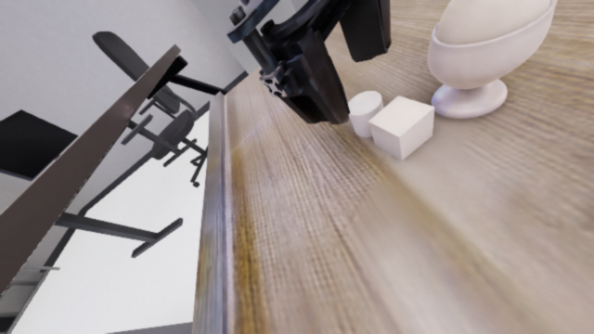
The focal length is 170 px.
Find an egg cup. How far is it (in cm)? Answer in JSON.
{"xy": [465, 78], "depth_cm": 10.3}
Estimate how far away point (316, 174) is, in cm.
17.2
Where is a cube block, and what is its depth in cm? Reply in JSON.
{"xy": [404, 117], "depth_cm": 12.1}
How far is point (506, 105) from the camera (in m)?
0.120
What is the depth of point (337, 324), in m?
0.105
